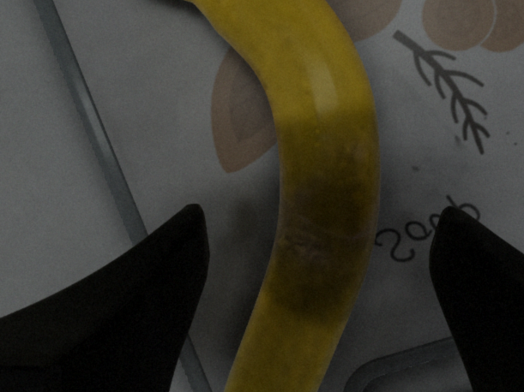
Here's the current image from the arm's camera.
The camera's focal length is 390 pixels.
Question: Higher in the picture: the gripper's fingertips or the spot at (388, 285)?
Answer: the gripper's fingertips

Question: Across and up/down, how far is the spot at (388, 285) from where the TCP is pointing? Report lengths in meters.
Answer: right: 0.027 metres, down: 0.039 metres

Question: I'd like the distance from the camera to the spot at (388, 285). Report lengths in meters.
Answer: 0.155 metres

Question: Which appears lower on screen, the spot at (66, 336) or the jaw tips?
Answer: the spot at (66, 336)

